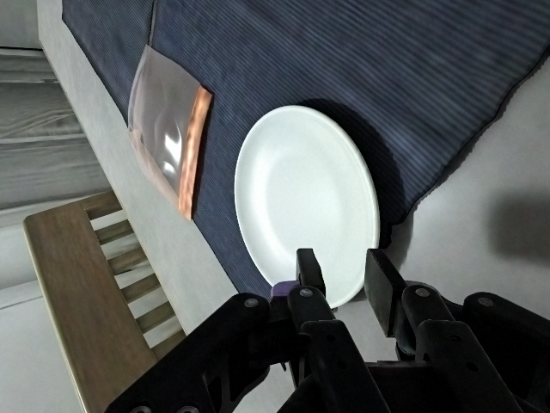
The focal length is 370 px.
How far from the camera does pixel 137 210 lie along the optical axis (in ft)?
1.775

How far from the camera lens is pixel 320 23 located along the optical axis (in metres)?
0.223

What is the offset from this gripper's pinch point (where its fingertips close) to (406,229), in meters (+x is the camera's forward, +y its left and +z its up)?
(0.037, -0.044, 0.015)

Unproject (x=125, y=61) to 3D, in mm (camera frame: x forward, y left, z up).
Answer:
(467, 190, 183)

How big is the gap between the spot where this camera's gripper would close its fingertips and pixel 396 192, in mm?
62

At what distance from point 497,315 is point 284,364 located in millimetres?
233

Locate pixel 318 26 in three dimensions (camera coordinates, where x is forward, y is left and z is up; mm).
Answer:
(224, -26, 109)

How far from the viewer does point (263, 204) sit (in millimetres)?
291

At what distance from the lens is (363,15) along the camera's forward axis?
0.200 metres

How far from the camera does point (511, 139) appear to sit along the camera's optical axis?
0.523 feet

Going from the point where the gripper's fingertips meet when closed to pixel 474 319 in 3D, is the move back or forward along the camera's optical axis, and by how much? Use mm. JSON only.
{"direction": "back", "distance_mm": 54}

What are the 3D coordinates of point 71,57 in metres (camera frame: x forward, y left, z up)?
(0.658, 0.363, 0.266)

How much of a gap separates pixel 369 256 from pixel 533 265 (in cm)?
7.2

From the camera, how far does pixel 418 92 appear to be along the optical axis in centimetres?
18.4

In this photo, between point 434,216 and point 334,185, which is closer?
point 434,216

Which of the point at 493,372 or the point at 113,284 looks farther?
the point at 113,284

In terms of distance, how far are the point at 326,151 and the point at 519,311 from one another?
0.140 m

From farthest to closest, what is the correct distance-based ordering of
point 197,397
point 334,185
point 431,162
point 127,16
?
point 127,16, point 334,185, point 431,162, point 197,397

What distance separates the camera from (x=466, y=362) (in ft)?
0.279

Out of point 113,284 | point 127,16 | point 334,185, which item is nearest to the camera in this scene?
point 334,185

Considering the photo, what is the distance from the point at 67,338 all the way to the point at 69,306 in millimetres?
51

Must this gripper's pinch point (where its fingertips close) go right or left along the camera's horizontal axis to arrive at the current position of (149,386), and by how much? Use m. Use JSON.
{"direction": "left", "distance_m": 0.058}

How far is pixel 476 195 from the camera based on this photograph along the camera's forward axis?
0.573 feet

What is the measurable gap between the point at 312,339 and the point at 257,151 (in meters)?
0.202

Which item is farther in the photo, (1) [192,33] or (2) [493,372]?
(1) [192,33]

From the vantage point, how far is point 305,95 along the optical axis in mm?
243

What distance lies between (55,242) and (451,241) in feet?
2.069
